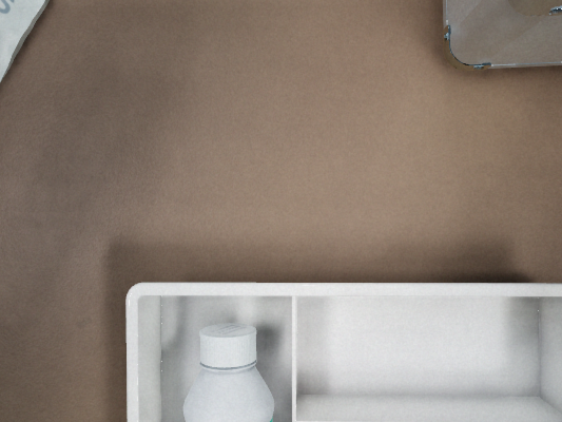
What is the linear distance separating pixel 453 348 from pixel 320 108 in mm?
158

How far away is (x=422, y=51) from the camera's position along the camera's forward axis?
0.31 m

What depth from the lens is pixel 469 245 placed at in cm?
31.0

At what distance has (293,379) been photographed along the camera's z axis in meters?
0.28

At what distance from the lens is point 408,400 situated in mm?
303

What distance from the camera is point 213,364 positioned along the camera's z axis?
27.5cm

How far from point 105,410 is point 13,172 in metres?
0.15

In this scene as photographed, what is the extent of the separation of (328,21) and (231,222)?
0.420ft

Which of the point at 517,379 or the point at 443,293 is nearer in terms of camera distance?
the point at 443,293

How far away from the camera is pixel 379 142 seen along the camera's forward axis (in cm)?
31.0

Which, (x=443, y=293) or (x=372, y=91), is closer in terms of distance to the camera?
(x=443, y=293)

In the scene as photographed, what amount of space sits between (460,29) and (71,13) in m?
0.22

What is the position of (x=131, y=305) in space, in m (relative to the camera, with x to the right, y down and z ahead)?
(-0.076, 0.048, 0.276)

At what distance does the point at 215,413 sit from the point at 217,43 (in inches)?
7.92

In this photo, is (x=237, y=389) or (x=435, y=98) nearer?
(x=237, y=389)

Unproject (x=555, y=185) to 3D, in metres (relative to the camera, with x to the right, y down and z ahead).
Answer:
(0.157, -0.015, 0.307)

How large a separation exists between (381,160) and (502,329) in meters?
0.12

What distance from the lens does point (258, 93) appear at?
312 mm

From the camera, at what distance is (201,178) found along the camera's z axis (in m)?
0.32

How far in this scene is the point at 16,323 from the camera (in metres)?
0.32

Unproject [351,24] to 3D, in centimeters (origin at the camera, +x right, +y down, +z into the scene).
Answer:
(4.0, -10.7, 30.9)
